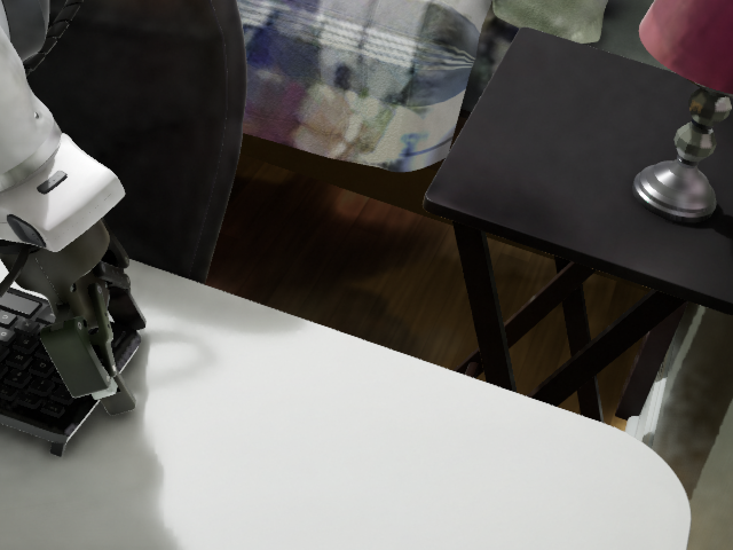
Tell me the distance from the camera to the side table at 599,112. (Unit: centimeters) 158 cm
The spot at 588,224 farther than the spot at 443,385 by (centimeters)? 36 cm
quick check: the spot at 702,484 or the spot at 26,93 closer to cam? the spot at 26,93
As seen in the photo, which lies farther from the camera: the spot at 473,358 or the spot at 290,283? the spot at 290,283
How far is the spot at 62,535 from me, looking through this camera (centimeters)? 84 cm
